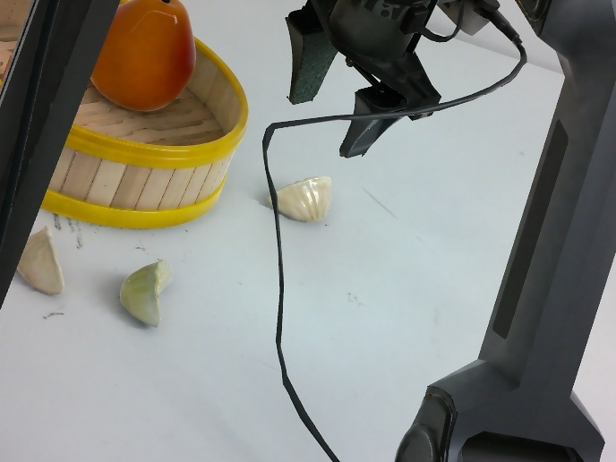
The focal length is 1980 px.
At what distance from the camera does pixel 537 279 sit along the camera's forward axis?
1.013m

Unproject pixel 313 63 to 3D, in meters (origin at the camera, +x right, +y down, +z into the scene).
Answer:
(0.004, -0.119, 1.412)

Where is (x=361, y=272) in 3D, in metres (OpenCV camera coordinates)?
(0.039, 0.030, 1.438)

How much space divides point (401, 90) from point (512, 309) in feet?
1.117

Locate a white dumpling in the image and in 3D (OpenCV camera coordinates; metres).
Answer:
(296, 200), at (-0.008, -0.023, 1.455)

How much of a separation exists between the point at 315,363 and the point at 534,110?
55.3cm

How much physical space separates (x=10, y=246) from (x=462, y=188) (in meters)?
0.810

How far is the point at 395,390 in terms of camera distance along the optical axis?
52.29 inches

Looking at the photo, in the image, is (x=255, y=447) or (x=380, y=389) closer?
(x=255, y=447)

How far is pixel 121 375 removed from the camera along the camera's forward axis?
1.223 m

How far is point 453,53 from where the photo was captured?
183.0 centimetres

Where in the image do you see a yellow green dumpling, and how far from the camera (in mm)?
(142,299), 1270 mm

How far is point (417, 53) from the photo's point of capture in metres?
1.798

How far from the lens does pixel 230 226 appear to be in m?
1.419

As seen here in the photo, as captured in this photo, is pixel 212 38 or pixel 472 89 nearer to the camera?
pixel 212 38

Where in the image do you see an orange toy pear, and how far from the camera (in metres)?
(157,35), 1.404 metres

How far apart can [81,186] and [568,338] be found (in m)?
0.436

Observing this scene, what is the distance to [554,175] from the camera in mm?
1016

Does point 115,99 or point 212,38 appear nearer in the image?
point 115,99

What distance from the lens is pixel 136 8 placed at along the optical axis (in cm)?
140.9
